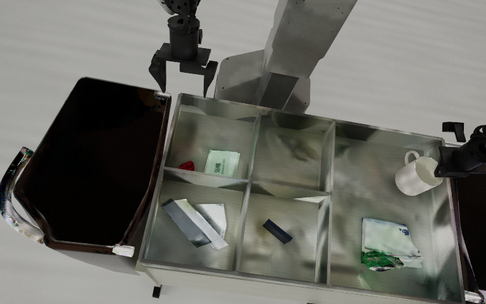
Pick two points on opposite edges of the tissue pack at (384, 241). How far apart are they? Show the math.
Actual size ~ 12.8 cm
Opposite edges: (361, 240), (413, 244)
Size in pixels = sqrt((413 - 361)**2 + (244 - 240)**2) = 52 px
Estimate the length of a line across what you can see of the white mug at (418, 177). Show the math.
Actual size ~ 11.5 cm
Opposite edges: (410, 195), (429, 157)
Size in pixels = sqrt((429 - 410)**2 + (195 - 157)**2) = 42 px
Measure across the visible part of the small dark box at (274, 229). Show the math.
Actual size ~ 7.5 cm
Opposite edges: (265, 222), (289, 241)
Size in pixels = sqrt((289 - 265)**2 + (241 - 222)**2) = 31 px
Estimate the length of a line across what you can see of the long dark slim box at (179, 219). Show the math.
Actual size ~ 14.6 cm
Opposite edges: (164, 202), (204, 245)
Size in pixels = sqrt((204 - 164)**2 + (245 - 202)**2) = 59 px
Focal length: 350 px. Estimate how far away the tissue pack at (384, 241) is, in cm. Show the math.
Distance from the camera = focal length * actual size / size in pixels = 350 * 12.8 / 52 = 86.2 cm
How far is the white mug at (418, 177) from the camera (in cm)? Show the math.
Distance from the camera = focal length * actual size / size in pixels = 350 * 11.5 / 42 = 95.8 cm
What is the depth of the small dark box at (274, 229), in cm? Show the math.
Distance from the camera = focal length * actual size / size in pixels = 350 * 7.5 / 31 = 84.7 cm
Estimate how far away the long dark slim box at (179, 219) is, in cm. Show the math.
Distance from the camera = focal length * actual size / size in pixels = 350 * 14.6 / 59 = 86.6 cm
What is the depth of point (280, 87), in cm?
138.0
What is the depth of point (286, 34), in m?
1.09
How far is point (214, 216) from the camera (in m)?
0.88
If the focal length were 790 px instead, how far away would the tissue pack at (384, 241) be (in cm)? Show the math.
Distance from the camera = focal length * actual size / size in pixels = 790 * 12.8 / 52 = 194.5 cm
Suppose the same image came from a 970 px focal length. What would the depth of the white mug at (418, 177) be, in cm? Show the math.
Distance from the camera = focal length * actual size / size in pixels = 970 * 11.5 / 42 = 265.6 cm
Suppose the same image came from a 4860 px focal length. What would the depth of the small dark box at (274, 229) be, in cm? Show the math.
Distance from the camera = focal length * actual size / size in pixels = 4860 * 7.5 / 31 = 1175.8 cm
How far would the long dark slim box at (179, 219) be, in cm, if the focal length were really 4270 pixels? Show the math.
Distance from the camera = focal length * actual size / size in pixels = 4270 * 14.6 / 59 = 1056.6 cm
